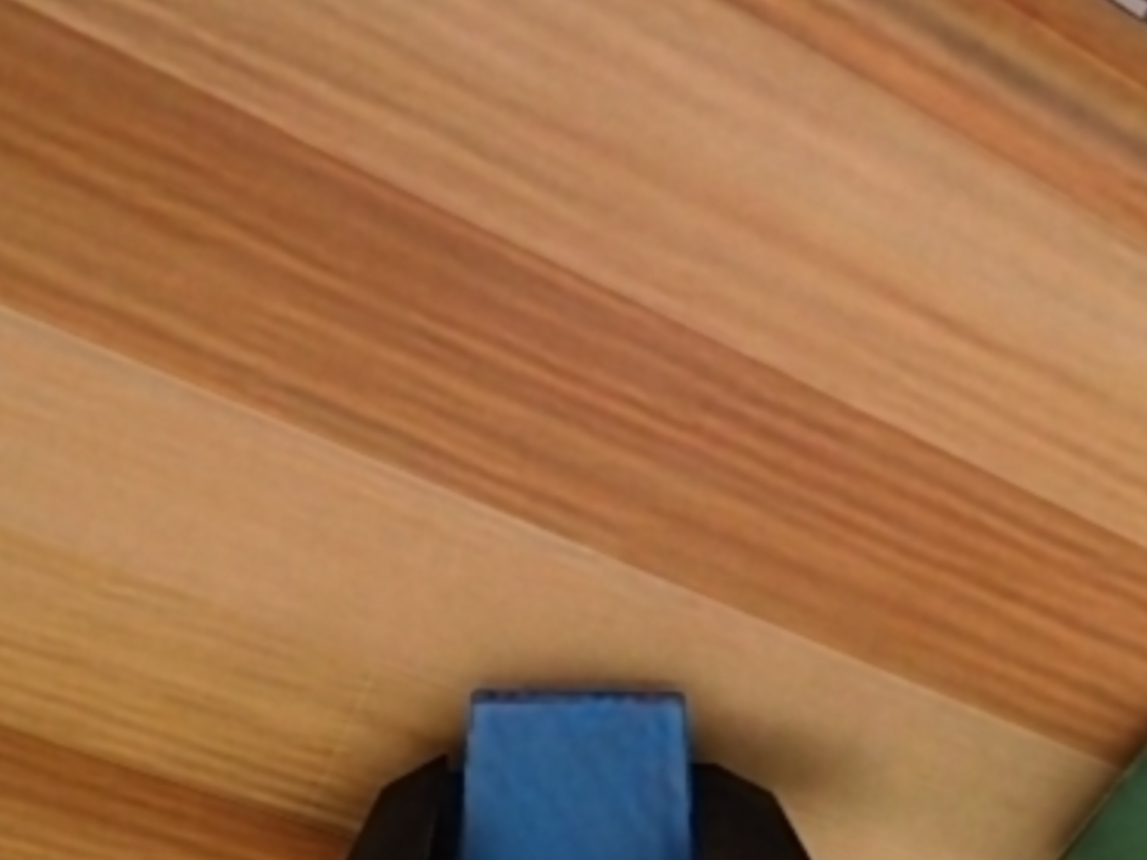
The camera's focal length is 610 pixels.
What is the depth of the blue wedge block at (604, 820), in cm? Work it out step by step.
Real size ≈ 2.9 cm
Edge pixels: (461, 819), (691, 822)
Size in the image = sqrt((691 - 461)^2 + (822 - 819)^2) = 230 px
Depth = focal length * real size / size in the image = 610 * 2.9 / 230 = 7.7 cm
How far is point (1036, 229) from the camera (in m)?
0.068
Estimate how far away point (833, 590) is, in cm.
8.2
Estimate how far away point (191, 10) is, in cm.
6.1
